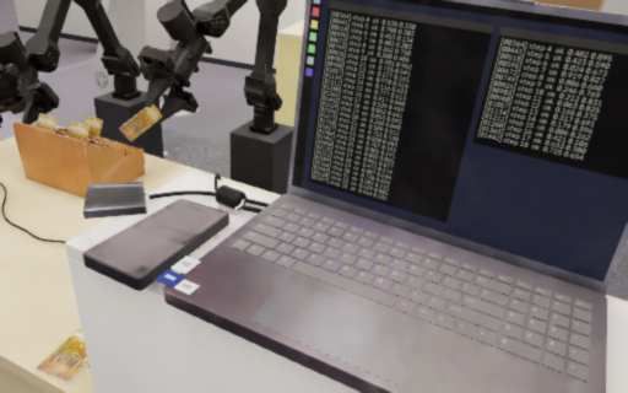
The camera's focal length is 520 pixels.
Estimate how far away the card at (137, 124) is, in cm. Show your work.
Real span ≈ 8.4 cm
Edge pixels: (125, 135), (157, 109)
Apparent span = √((157 − 125)² + (135 − 109)²) = 41 px
Distance from the camera = focal length × real span ÷ apparent span = 520 × 8.4 ÷ 41 = 106.5 cm
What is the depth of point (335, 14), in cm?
52.9
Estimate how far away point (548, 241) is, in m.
0.502
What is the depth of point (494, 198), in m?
0.513
